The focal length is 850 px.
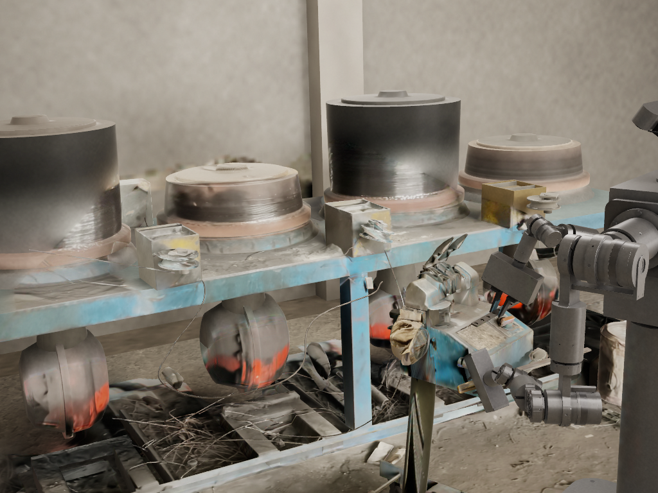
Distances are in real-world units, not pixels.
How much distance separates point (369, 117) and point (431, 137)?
28.2 centimetres

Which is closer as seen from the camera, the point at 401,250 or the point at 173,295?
the point at 173,295

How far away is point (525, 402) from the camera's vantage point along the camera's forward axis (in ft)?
5.872

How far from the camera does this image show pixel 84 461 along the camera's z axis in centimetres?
335.3

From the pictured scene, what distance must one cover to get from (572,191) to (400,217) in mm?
974

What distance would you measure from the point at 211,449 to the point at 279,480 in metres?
0.359

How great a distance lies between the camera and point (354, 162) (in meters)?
3.697

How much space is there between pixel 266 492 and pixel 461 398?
113.3cm

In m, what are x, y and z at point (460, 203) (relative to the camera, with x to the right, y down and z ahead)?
(0.604, -0.196, 3.918)

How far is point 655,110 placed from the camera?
182.7cm

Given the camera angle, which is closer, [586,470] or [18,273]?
[18,273]

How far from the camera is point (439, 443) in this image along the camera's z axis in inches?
137.76

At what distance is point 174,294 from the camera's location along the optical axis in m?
2.947

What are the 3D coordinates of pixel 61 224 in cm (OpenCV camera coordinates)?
(-93.5, -7.5, 297.8)

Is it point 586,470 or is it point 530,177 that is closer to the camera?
point 586,470

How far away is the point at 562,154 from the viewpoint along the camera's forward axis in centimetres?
404.6

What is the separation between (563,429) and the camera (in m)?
3.606
